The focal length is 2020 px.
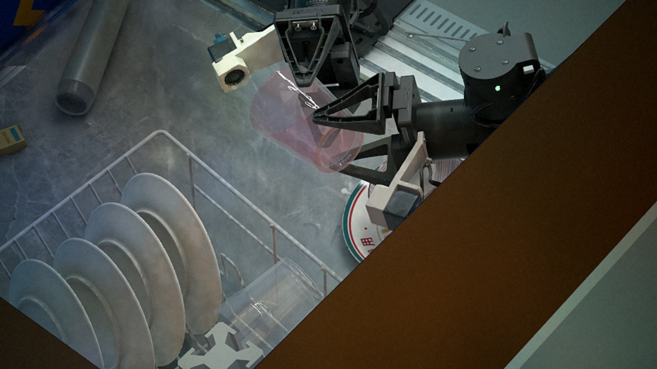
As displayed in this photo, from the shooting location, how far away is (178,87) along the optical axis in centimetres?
239.6

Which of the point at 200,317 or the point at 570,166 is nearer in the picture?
the point at 570,166

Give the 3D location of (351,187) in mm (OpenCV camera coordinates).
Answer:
(26, 3, 2245)

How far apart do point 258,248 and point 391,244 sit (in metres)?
1.26

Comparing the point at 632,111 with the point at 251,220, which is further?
the point at 251,220

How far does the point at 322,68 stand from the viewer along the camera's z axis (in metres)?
2.06

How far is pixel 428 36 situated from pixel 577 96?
1.33 metres

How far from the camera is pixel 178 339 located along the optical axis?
2066 mm

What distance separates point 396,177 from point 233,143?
47.2cm

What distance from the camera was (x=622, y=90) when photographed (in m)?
1.07

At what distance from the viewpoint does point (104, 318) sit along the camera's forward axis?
2.05 metres

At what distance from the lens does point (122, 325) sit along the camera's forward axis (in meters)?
2.03

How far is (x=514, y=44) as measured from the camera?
1.85 m

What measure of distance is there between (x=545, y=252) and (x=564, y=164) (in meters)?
0.06

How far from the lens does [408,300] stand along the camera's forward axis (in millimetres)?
1001

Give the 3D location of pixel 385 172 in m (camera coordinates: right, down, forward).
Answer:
(0.056, -0.012, 1.964)

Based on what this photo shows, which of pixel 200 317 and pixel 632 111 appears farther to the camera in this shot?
pixel 200 317
